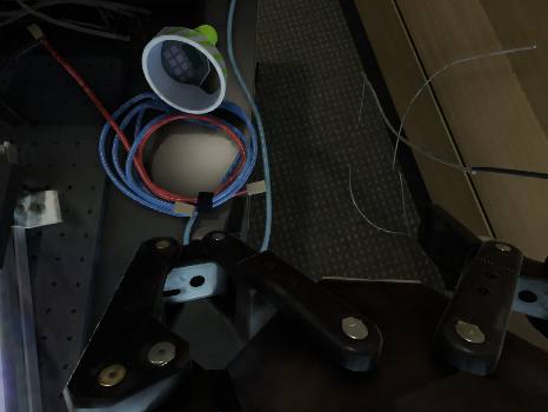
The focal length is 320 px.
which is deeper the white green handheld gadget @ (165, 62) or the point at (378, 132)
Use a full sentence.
Measured from the camera, the farther of the white green handheld gadget @ (165, 62) and the point at (378, 132) is the point at (378, 132).

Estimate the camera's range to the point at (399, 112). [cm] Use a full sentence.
The point at (399, 112) is at a depth of 102.0 centimeters.

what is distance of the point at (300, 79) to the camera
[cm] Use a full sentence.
The point at (300, 79) lies at roughly 117.7 centimeters from the camera.

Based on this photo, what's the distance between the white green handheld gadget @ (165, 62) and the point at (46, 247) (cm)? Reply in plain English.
Straight-line distance, the white green handheld gadget @ (165, 62) to the point at (46, 247): 23.7 centimeters.

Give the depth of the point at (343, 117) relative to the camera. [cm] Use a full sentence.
The range from the camera to the point at (343, 117) is 115.6 centimeters.

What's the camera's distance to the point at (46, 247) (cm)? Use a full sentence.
In this image, the depth of the point at (46, 247) is roughly 33.3 centimeters.

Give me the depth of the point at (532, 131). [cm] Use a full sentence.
Along the camera's viewing axis, the point at (532, 131) is 58.3 centimeters out.

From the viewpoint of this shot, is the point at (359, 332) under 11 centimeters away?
yes

